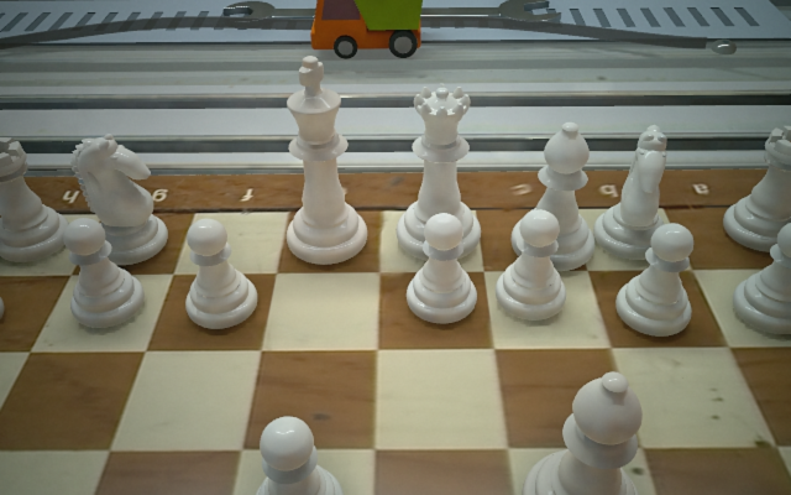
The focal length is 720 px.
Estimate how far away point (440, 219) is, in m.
0.15
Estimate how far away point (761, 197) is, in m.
0.18
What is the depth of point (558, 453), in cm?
12.8
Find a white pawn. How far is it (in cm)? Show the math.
Position in the image: (225, 287)
Opposite edges: (221, 222), (221, 328)
Apparent span = 328 - 222 = 106 px
Actual span ~ 2.5 cm
Depth = focal length * actual span / apparent span = 720 * 2.5 / 106 = 17.0 cm
